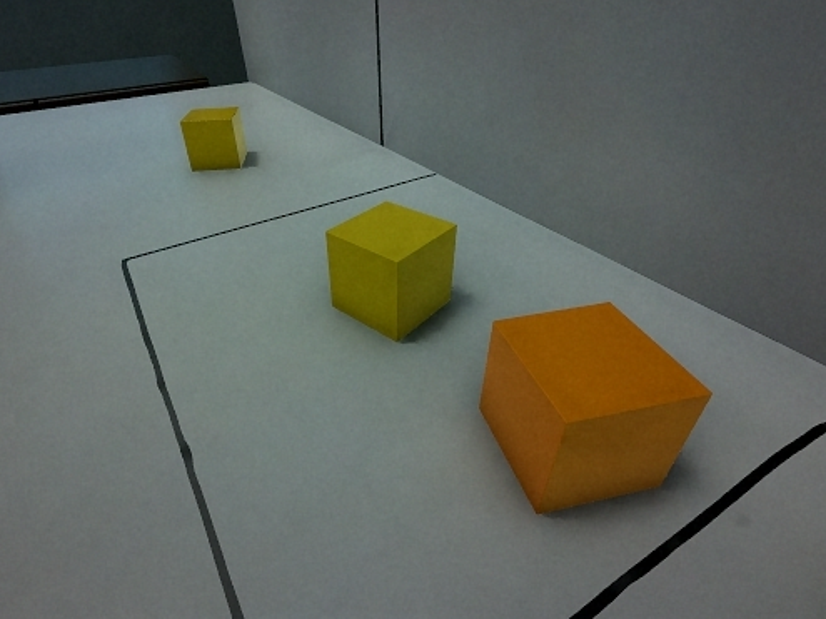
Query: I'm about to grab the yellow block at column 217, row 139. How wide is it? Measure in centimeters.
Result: 4.7cm
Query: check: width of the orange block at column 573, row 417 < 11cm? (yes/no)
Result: yes
